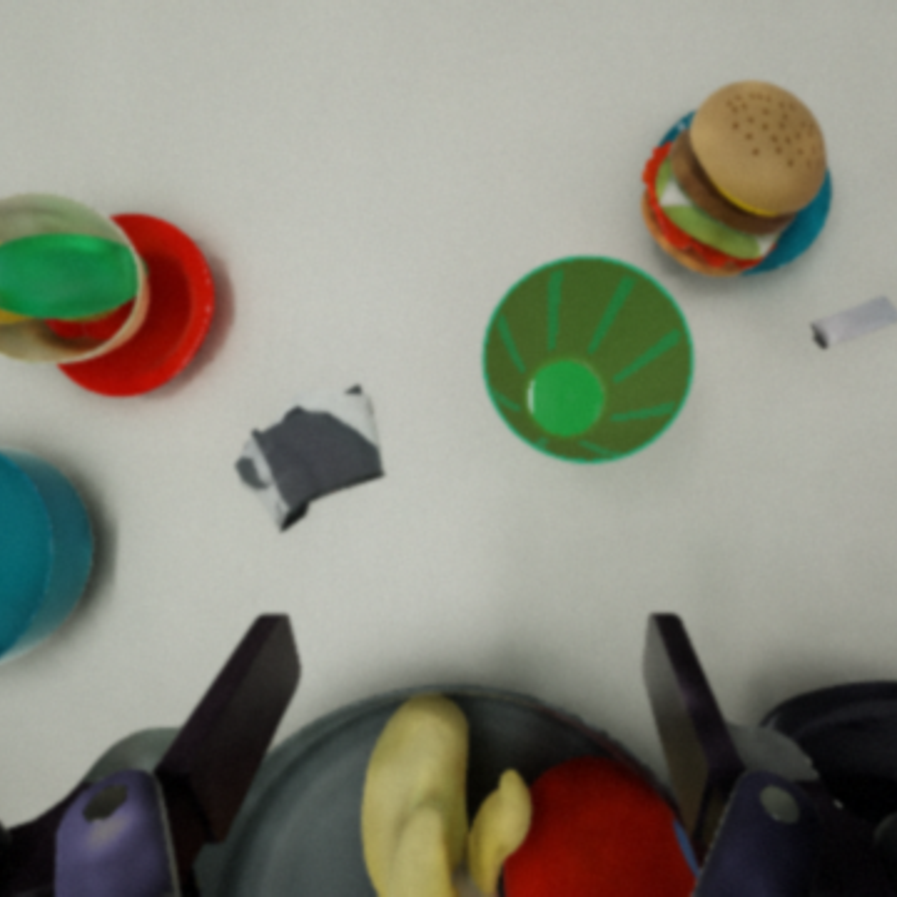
Operator: In the eye-in-hand camera, how far vertically is the green yellow toy @ 75,282 from the gripper's approach line (mm)? Answer in JSON. Positive means down.
Robot: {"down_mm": -75}
Operator: If you want to line up with the green cup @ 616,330, is it a left or a right move? Answer in JSON.
Robot: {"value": "right"}
Operator: In camera terms, does the TCP go up or down to point at the toy burger @ 713,208? Answer in JSON.
Robot: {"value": "up"}
Operator: How far the fingers are from the point at 479,223 (mm)? Answer in JSON.
Robot: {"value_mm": 218}
Operator: How far would the fingers have to move in a straight line to touch the point at 270,761 (mm)? Answer in JSON.
Robot: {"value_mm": 158}
Operator: Does the point at 3,474 appear on the left or right relative to the tool tip? Answer in JSON.
Robot: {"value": "left"}
Operator: Estimate how far from the lens the green yellow toy @ 75,282 is. (in mm) Answer in JSON.
Robot: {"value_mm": 218}
Operator: Which way, and how far, should the hand shift sideways to be centered on the green yellow toy @ 75,282 (mm)? Answer in JSON. Positive means right.
Robot: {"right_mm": -190}
